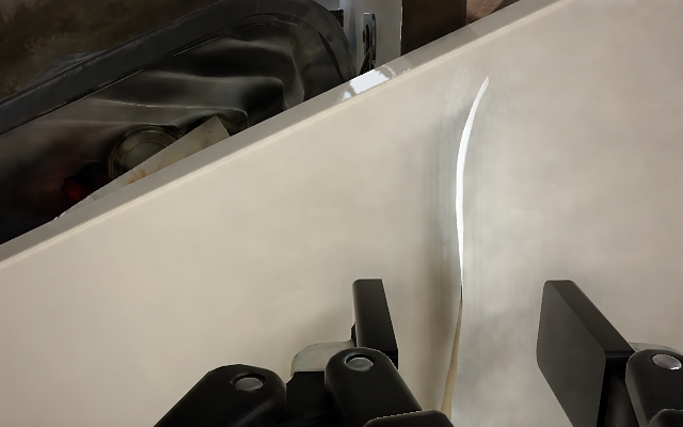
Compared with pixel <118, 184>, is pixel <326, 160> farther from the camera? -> No
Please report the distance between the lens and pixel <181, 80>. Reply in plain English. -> Its depth is about 52.7 cm.
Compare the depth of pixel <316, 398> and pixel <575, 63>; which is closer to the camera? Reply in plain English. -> Pixel <316, 398> is closer.
